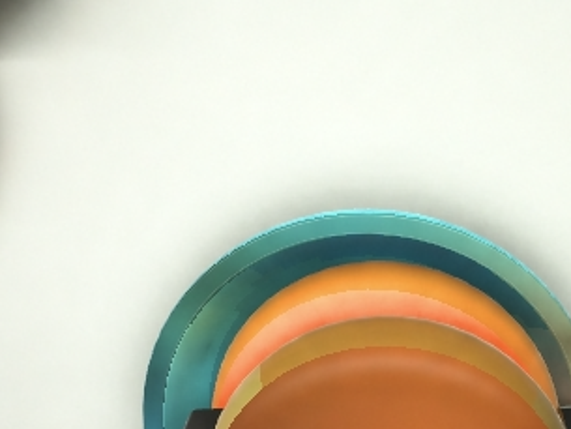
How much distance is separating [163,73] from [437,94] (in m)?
0.057

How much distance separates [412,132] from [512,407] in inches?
2.38

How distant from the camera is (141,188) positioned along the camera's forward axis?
0.477 feet

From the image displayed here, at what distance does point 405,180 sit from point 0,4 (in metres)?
0.090

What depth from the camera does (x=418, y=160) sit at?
0.132m

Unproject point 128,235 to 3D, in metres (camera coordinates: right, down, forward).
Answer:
(-0.034, 0.005, 0.148)

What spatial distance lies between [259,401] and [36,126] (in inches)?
3.14

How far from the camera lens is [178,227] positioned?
14.6cm

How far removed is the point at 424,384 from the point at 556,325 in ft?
0.126

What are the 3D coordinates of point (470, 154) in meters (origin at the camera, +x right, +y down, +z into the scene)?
(0.039, -0.013, 0.129)

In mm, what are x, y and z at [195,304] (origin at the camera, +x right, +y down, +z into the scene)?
(-17, 18, 132)

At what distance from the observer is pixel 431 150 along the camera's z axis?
131mm

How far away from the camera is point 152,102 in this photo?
0.140 meters

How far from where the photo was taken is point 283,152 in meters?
0.137

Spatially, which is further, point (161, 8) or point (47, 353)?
point (47, 353)

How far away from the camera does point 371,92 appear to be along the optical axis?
131mm

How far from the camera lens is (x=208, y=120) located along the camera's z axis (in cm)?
13.9

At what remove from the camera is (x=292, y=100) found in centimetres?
13.4

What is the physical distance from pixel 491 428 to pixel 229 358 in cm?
5.5
